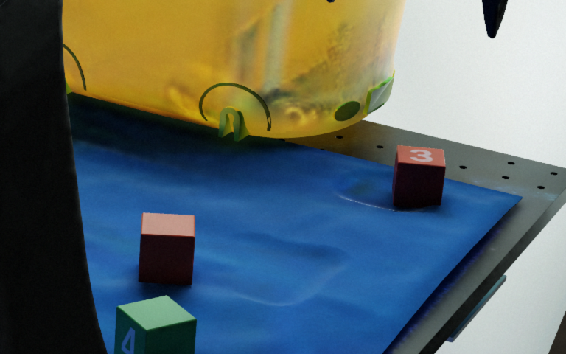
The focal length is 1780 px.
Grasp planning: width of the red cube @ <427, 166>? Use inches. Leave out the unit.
1.3

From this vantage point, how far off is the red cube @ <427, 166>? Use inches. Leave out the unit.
43.3

